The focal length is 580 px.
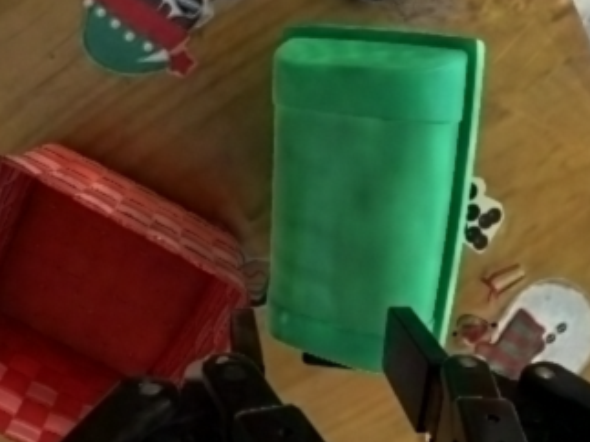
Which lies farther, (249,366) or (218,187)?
(218,187)

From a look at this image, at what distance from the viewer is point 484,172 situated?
1.069ft

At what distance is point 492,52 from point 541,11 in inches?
1.62

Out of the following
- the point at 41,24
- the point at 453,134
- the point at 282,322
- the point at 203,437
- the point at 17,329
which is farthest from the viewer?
the point at 17,329

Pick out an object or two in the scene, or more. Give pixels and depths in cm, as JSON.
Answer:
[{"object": "green box", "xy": [406, 103], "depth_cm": 17.8}]

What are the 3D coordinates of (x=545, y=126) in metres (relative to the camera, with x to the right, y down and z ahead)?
(0.148, -0.059, 0.321)

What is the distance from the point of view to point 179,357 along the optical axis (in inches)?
11.84

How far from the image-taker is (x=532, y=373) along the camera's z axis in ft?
0.406

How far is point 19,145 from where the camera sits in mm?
289

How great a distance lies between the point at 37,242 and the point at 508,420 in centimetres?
27.8

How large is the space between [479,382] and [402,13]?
228 mm

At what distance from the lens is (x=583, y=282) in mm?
357

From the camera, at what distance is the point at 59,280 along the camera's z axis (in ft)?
1.025

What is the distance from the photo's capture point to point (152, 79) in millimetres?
289

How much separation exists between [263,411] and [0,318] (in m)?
0.272

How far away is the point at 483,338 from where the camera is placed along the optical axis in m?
0.360

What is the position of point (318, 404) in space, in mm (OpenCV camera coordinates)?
(16, 118, 361)

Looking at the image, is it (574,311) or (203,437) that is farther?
(574,311)
